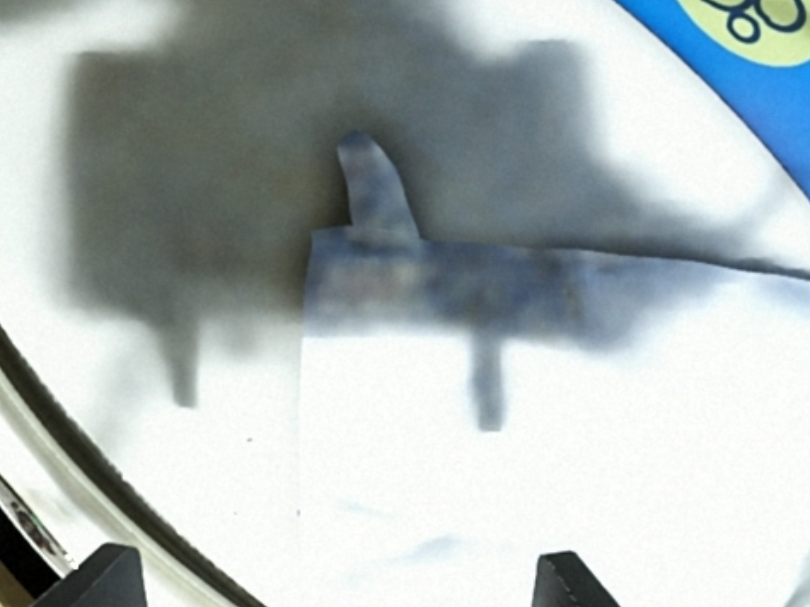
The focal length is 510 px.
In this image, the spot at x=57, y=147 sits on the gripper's left.
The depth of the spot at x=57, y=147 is 13.0 cm.
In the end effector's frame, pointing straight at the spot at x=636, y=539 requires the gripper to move down.
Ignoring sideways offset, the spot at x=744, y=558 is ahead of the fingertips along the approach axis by 3.7 cm.
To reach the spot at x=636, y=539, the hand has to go right.
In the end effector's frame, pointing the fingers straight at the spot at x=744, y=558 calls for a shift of 12.8 cm right and 3.7 cm down.
